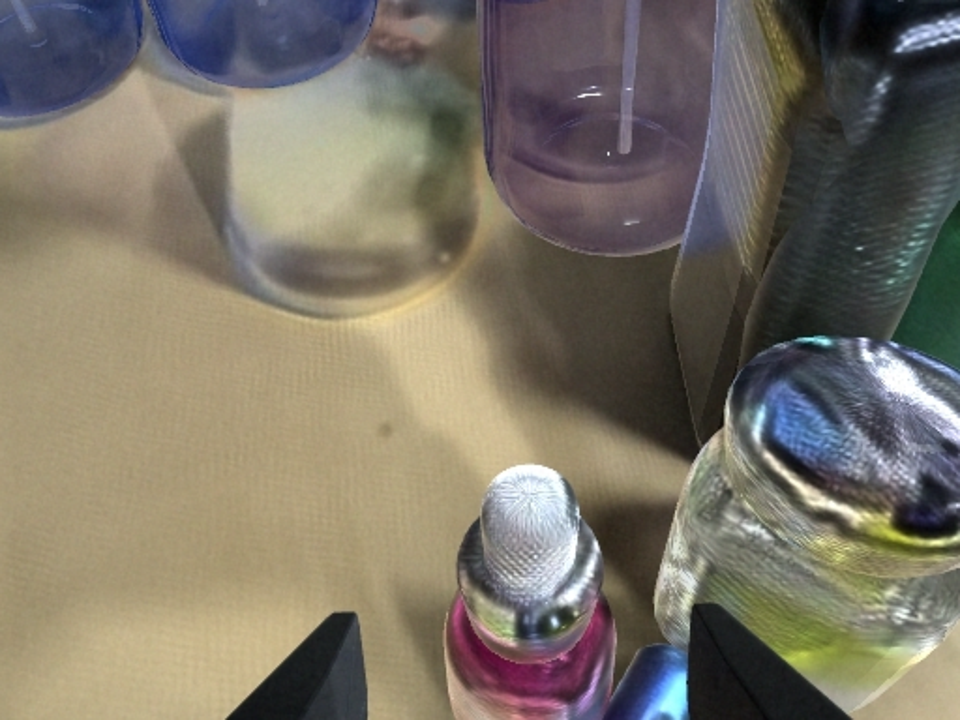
The spot at pixel (743, 304) lies roughly 4 inches from the fingertips.
The spot at pixel (850, 317) lies roughly 4 inches from the fingertips.
The camera is separated from the small pink bottle at pixel (535, 599) by 6 inches.
